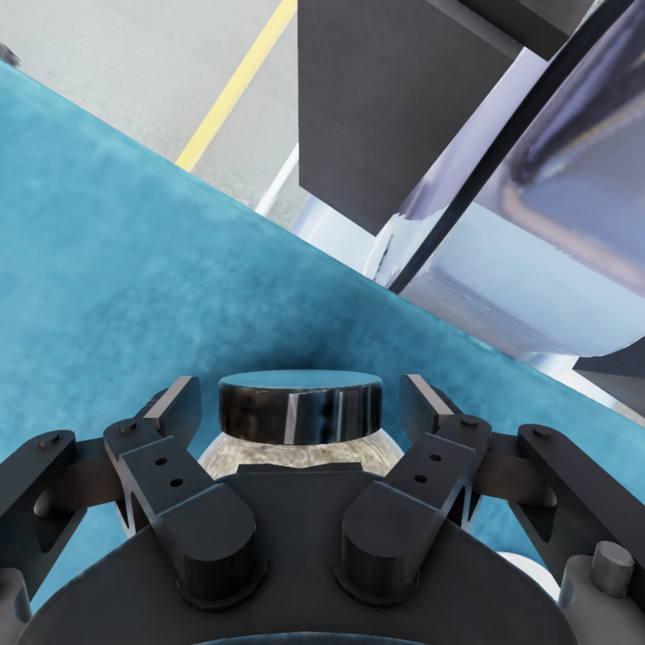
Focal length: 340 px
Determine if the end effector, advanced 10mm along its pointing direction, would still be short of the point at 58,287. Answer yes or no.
yes
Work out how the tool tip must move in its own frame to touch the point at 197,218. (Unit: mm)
52mm left / 76mm up / 39mm forward
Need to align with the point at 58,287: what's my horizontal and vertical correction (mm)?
120mm left / 43mm up
